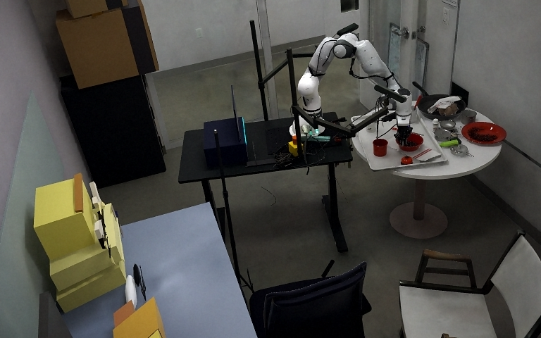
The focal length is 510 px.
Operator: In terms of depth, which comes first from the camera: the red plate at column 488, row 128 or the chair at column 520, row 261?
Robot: the chair
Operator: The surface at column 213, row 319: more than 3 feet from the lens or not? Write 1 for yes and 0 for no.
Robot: 1
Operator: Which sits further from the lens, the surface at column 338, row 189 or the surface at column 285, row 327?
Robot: the surface at column 338, row 189
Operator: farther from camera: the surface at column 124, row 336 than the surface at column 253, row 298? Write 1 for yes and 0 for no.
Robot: 0
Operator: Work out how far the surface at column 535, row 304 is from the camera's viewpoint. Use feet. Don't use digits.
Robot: seven feet
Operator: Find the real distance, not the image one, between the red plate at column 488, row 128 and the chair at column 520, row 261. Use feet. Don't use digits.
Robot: four feet
